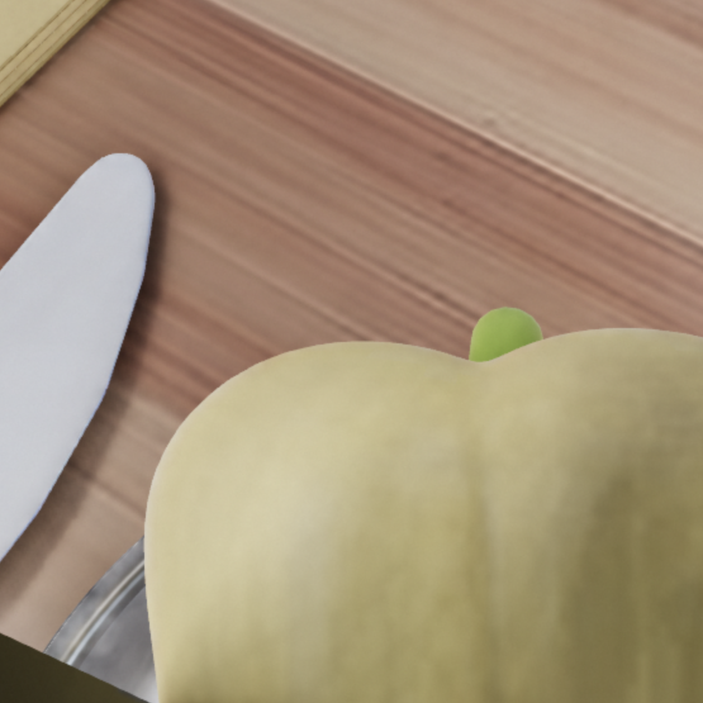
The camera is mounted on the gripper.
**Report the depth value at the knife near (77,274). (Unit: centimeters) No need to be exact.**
About 16 cm.

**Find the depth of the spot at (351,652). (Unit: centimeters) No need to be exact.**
Depth: 6 cm.

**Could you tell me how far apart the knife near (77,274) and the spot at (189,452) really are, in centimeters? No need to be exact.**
Close to 10 cm.

